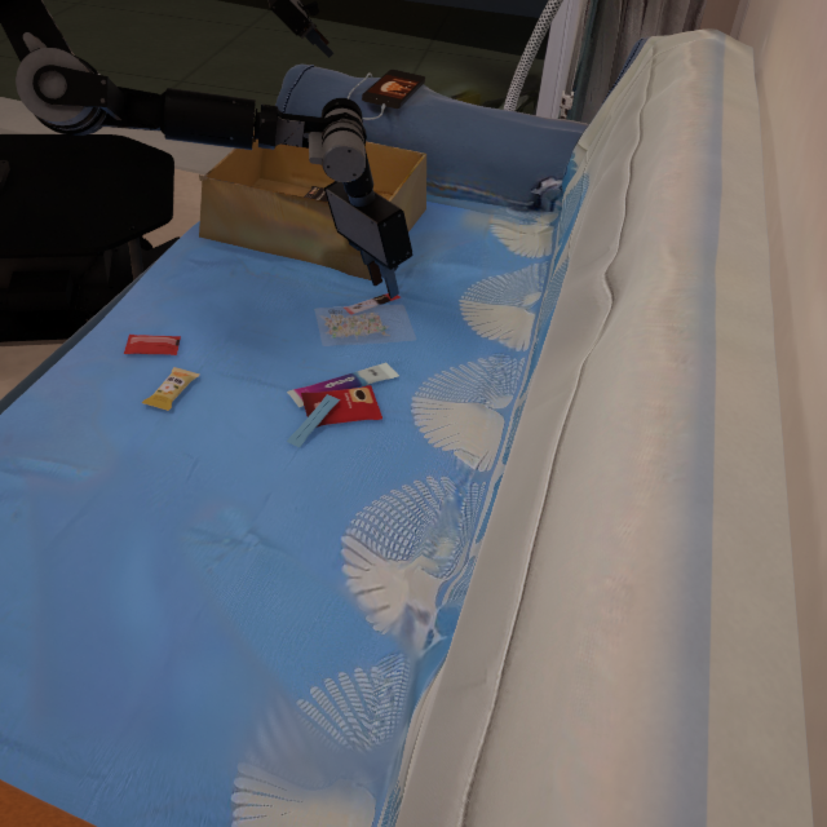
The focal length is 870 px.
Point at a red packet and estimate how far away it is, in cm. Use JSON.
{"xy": [137, 345], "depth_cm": 124.9}
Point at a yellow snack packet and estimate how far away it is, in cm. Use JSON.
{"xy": [177, 377], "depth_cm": 118.9}
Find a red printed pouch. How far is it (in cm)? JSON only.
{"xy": [365, 410], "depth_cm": 117.4}
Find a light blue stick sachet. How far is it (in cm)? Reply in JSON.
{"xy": [314, 418], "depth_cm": 114.7}
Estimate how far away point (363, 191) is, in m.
1.238
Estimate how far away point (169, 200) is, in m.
1.684
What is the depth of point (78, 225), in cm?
157.8
